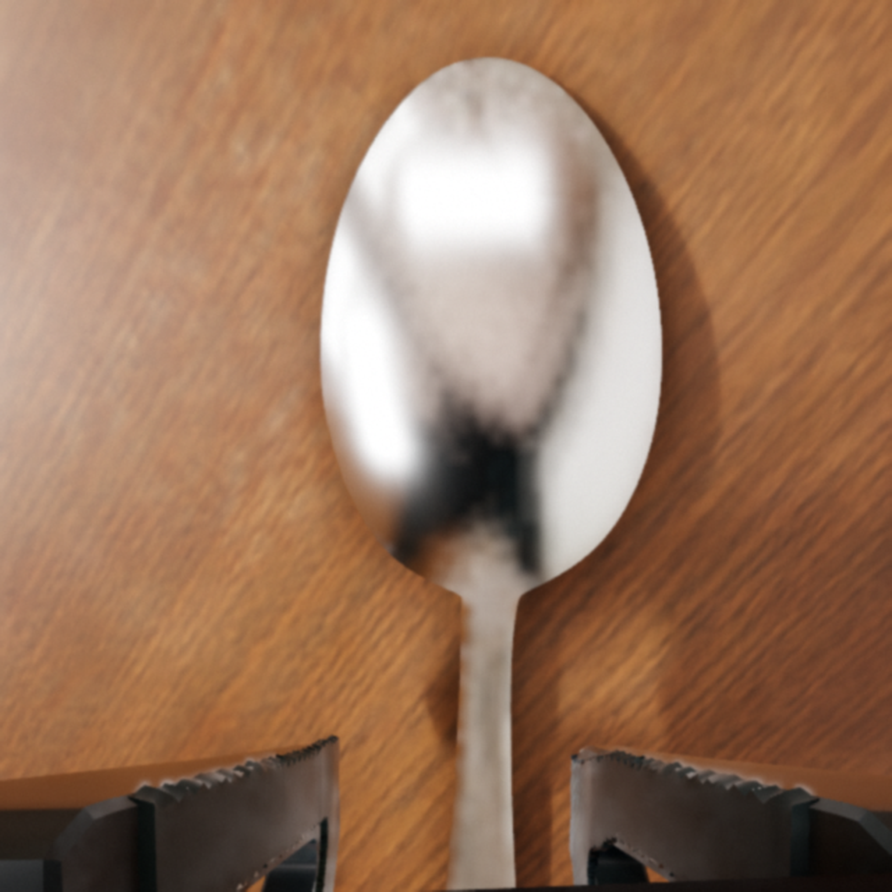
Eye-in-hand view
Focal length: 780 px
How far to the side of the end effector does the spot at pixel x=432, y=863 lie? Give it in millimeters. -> 4 millimeters to the left
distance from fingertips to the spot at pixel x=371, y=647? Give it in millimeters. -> about 25 millimeters
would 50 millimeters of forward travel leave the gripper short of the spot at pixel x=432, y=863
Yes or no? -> no
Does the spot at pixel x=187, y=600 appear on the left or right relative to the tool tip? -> left
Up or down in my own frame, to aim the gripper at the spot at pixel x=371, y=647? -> up
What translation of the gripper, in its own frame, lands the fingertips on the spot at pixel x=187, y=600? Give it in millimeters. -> 41 millimeters to the left, 25 millimeters up, 10 millimeters forward
